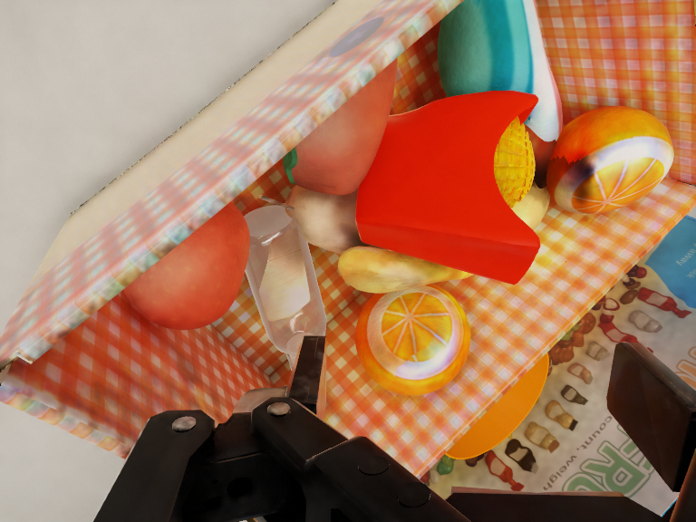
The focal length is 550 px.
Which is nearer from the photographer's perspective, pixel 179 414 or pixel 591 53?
pixel 179 414

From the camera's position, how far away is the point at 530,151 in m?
0.227

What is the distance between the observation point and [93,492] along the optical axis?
0.929 feet

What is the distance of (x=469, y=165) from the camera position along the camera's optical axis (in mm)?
219

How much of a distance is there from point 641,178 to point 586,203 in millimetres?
25

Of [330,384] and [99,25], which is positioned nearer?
[99,25]

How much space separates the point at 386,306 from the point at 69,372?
5.55 inches

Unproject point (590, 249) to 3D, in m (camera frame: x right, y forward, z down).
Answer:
(0.122, 0.279, -0.006)

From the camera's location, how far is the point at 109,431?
0.154m

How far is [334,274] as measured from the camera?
0.299m

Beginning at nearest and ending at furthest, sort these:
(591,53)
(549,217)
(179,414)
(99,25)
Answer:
(179,414) → (99,25) → (591,53) → (549,217)

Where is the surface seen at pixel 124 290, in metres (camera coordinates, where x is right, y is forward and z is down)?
(-0.082, 0.205, 0.011)

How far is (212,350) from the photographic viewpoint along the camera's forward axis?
0.838 feet

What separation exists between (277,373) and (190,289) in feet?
0.400

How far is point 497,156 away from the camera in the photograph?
0.223m

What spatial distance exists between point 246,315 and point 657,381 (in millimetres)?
193

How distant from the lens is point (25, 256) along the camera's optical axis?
21.7 cm

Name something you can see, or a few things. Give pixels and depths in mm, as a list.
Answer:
- red toy food [418,158]: 223 mm
- toy orange [406,350]: 246 mm
